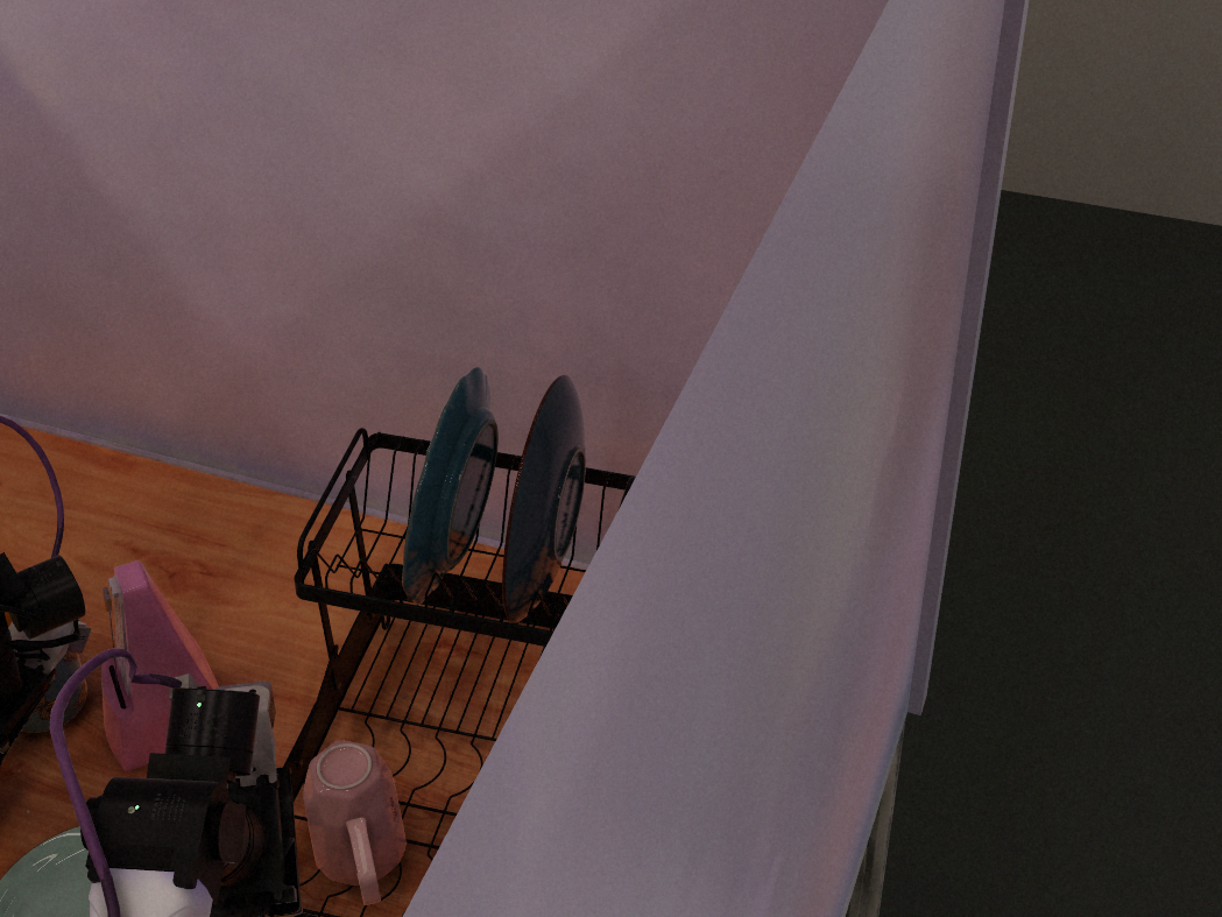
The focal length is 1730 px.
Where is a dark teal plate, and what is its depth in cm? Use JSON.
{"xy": [447, 520], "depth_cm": 142.2}
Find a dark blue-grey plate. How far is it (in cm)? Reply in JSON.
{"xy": [559, 501], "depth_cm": 141.4}
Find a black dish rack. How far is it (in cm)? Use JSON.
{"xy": [323, 709], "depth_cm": 161.6}
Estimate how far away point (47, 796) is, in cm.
162.4
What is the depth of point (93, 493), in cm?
195.3
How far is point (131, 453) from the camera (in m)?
2.021
